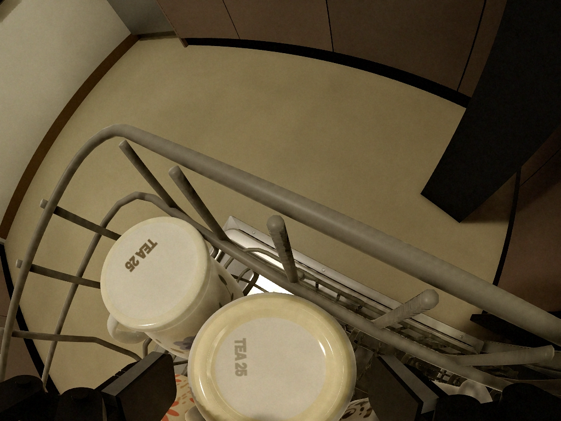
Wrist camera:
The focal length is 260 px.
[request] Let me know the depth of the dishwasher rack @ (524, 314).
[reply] 3.4 cm or so.
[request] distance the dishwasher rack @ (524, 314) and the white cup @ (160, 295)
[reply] Roughly 11.5 cm.
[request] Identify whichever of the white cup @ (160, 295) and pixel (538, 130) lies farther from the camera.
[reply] That's pixel (538, 130).
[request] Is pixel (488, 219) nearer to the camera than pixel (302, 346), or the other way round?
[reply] Pixel (302, 346).
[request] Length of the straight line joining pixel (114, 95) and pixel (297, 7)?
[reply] About 122.1 cm apart.
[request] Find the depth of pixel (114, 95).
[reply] 126.1 cm, roughly.
